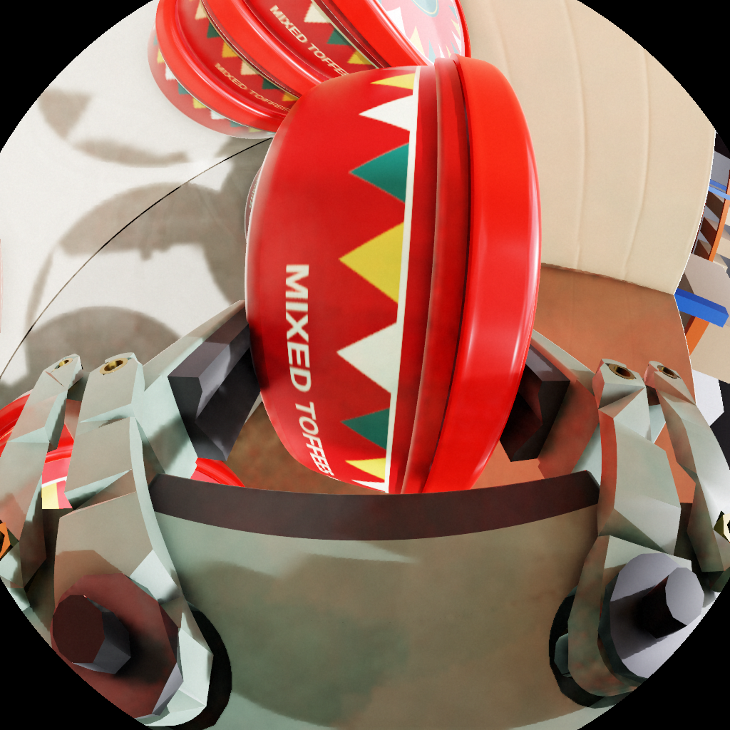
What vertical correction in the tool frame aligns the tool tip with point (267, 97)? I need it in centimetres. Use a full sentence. In the eye-in-hand camera, the up/down gap between the gripper's aim and point (267, 97) is 14.0 cm up.
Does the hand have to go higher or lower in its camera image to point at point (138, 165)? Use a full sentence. Seen from the hand camera, aiming at point (138, 165) calls for a shift up.
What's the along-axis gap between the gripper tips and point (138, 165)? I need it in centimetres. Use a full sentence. The forward distance from the fingertips along the gripper's axis to point (138, 165) is 10.7 cm.
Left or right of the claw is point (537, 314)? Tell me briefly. Relative to my fingers, point (537, 314) is on my right.
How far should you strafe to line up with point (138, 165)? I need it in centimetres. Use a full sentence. Seen from the wrist camera, point (138, 165) is offset from the fingertips by 18.1 cm left.
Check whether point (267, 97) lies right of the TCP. No
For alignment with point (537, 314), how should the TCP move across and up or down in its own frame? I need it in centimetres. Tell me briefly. You'd move 20.3 cm right and 5.0 cm down.
